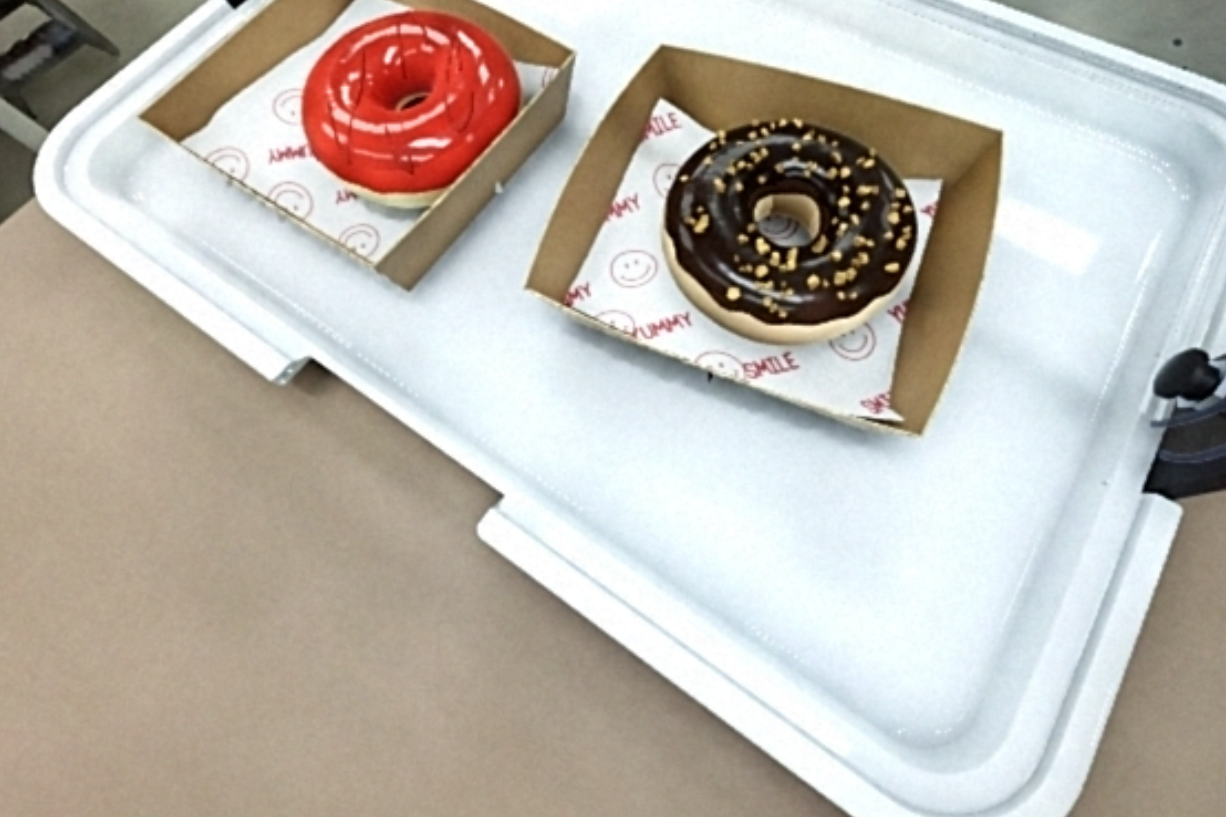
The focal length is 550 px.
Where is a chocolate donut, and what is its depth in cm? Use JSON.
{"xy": [853, 266], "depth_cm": 18.8}
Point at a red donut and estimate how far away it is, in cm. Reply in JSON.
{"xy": [445, 47], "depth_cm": 22.8}
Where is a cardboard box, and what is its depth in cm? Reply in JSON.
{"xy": [749, 96], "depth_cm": 23.5}
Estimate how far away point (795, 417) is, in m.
0.207
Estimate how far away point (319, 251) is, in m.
0.243
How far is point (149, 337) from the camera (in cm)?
23.8
